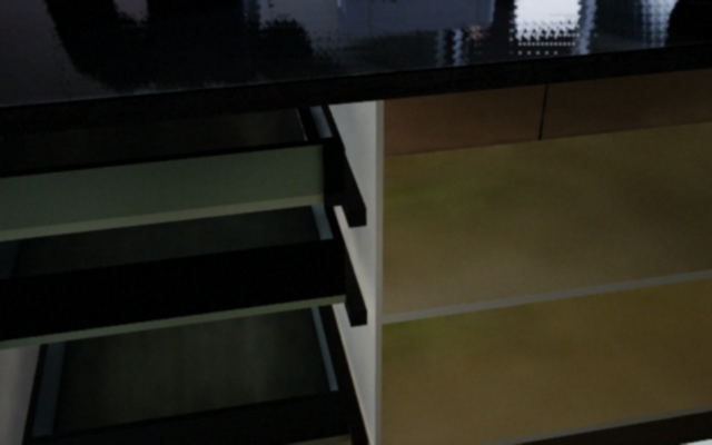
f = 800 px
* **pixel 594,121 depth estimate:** 1727 millimetres.
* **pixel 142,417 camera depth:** 1461 millimetres.
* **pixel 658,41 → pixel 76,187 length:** 797 millimetres.
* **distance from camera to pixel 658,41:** 1072 millimetres.
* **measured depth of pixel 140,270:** 1145 millimetres.
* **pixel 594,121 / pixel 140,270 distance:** 1052 millimetres.
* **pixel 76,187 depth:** 1037 millimetres.
